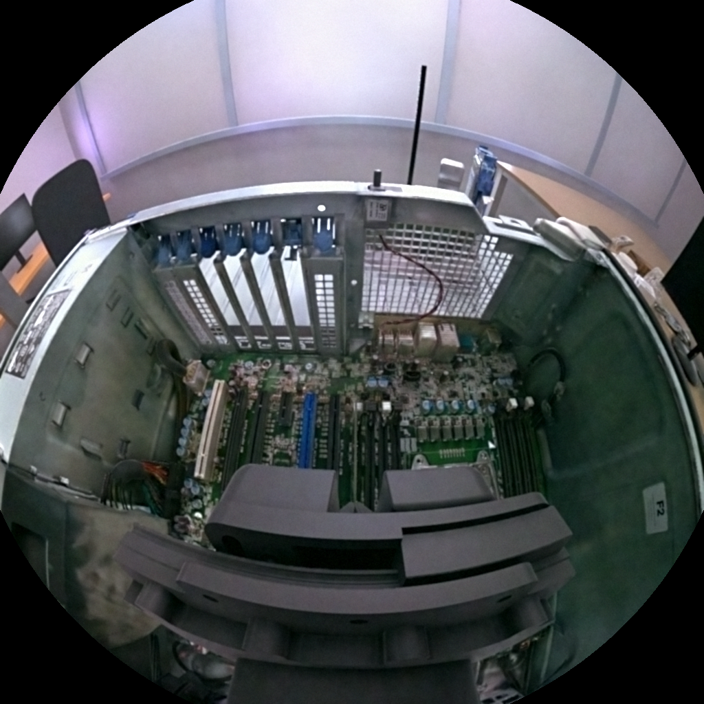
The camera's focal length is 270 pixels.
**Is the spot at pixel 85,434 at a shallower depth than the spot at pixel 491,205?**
yes

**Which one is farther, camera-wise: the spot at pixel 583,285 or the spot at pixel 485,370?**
the spot at pixel 485,370

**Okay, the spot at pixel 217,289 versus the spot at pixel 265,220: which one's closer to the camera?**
the spot at pixel 265,220

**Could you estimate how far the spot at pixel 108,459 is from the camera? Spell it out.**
eleven centimetres

